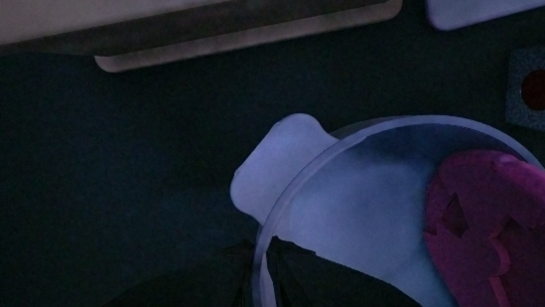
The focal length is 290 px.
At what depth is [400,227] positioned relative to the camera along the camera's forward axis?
16.6cm

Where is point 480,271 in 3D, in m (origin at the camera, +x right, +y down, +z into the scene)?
(0.085, 0.048, 0.123)

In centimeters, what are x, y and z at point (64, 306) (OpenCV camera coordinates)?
(-13.8, 10.1, 18.9)

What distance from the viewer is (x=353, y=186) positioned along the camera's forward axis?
0.519ft

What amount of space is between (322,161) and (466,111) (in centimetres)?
10.4

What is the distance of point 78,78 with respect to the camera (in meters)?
0.148

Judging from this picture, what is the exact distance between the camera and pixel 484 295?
12.4 centimetres

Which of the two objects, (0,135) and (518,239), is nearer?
(518,239)

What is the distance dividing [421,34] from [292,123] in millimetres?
95

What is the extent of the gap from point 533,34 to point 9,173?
289 mm

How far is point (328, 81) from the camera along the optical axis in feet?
0.490

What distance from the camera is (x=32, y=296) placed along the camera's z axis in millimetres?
187

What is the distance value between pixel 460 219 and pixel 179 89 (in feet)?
0.493

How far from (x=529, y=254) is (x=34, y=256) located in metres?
0.251

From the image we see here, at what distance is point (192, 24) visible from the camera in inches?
3.80

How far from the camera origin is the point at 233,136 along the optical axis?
0.516ft

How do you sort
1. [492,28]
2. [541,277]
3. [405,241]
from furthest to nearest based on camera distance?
[405,241]
[492,28]
[541,277]

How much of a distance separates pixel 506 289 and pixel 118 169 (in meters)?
0.189

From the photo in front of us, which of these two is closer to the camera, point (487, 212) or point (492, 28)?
point (487, 212)

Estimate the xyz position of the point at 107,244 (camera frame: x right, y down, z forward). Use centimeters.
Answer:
(-10.2, 5.6, 17.6)

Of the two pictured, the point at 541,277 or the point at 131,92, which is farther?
the point at 131,92

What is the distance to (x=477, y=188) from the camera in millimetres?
116

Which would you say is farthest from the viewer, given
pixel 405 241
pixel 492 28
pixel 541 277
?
pixel 405 241
